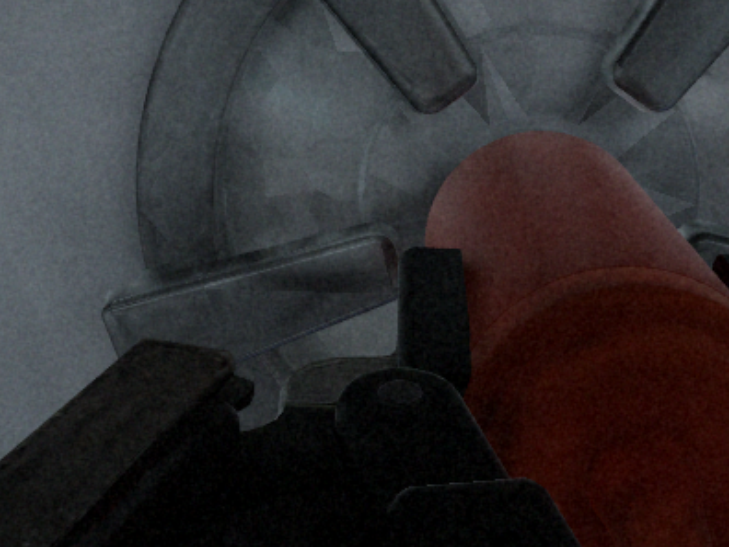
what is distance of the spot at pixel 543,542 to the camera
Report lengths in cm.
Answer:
Roughly 9.7 cm.
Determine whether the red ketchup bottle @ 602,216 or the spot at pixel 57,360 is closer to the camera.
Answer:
The red ketchup bottle @ 602,216.
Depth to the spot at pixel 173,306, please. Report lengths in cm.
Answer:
Roughly 21.5 cm.
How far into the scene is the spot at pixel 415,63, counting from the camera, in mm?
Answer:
Roughly 206 mm.
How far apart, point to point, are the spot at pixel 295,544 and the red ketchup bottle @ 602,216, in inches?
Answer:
Roughly 2.3 in.
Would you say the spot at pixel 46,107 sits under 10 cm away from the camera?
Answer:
No.
